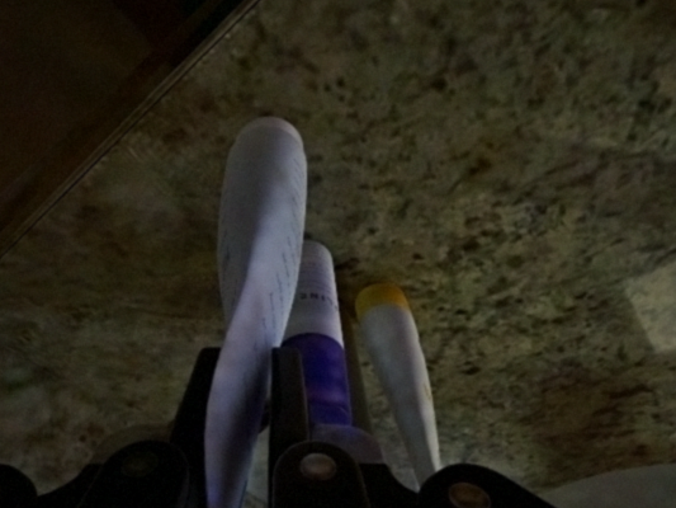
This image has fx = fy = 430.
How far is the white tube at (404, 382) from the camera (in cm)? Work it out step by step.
True size ≈ 2.5 cm
Edges: (383, 389), (427, 375)
Size in the image = √((427 − 383)² + (389 − 375)²) = 46 px
Depth = focal length × true size ÷ size in the image = 430 × 2.5 ÷ 46 = 23.4 cm
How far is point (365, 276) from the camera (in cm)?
29.4
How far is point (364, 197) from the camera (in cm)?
26.0
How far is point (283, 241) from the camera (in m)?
0.115
